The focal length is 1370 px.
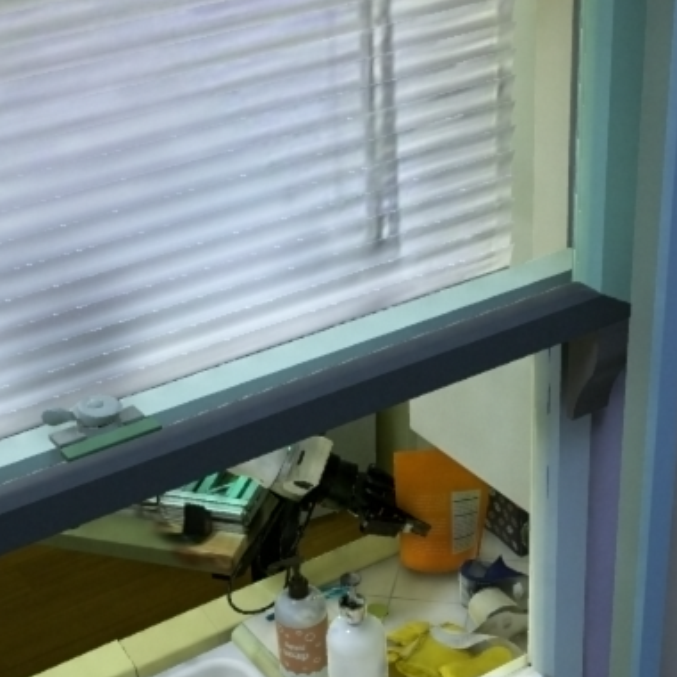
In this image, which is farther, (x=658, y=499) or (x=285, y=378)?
(x=658, y=499)

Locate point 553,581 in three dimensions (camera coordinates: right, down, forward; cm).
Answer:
(18.8, 21.3, 119.9)

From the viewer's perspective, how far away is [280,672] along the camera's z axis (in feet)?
5.758

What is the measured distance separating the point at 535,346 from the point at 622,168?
141mm

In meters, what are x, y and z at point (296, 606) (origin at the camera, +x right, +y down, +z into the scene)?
(-0.051, 0.329, 1.668)

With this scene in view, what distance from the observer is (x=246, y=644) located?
1.813m

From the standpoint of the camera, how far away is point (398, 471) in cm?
185.1

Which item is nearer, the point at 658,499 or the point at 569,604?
the point at 658,499

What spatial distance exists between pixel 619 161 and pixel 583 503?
1.072ft

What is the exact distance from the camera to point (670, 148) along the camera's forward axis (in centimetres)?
96.2

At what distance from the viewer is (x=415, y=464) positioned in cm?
184.7

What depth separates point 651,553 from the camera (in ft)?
3.674

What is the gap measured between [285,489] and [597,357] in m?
0.828

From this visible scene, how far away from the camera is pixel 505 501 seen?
193.0 centimetres

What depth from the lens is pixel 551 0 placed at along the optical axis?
40.79 inches

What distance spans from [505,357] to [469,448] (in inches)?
20.47

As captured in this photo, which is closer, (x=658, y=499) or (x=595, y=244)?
(x=595, y=244)

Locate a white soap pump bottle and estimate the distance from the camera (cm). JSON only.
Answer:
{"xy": [351, 660], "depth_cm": 160.1}
